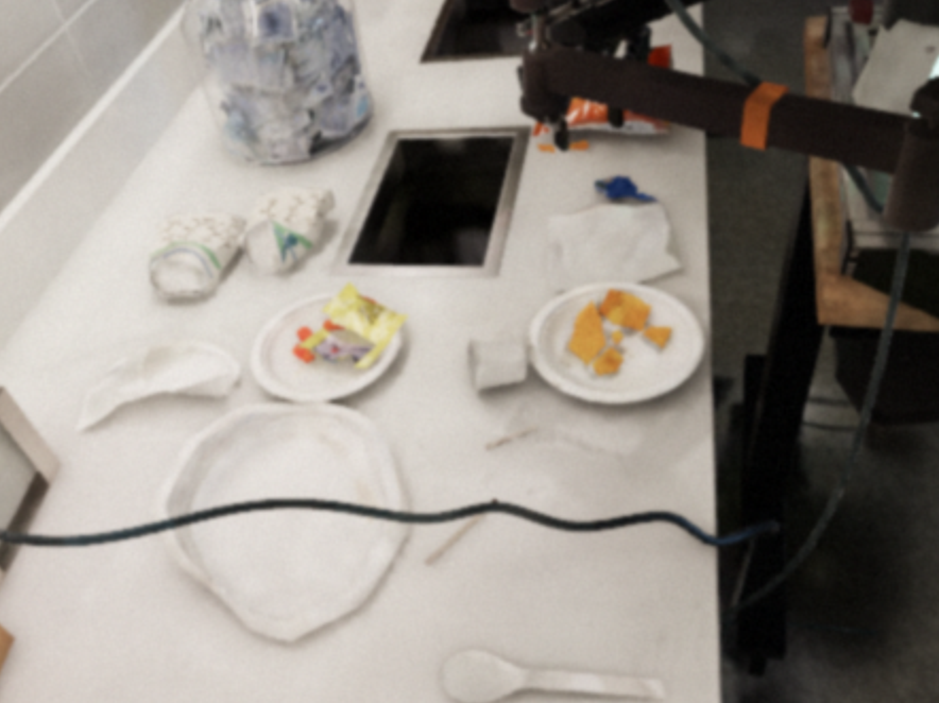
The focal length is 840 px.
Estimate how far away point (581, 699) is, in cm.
55.3
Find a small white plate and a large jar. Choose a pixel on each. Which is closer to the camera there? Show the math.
Small white plate: at (285, 366), depth ~ 82.5 cm
Large jar: at (306, 52), depth ~ 98.3 cm
Compare the depths: 82.5 < 98.3
Closer to the camera: small white plate
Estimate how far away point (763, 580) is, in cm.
137.2
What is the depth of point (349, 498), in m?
0.686
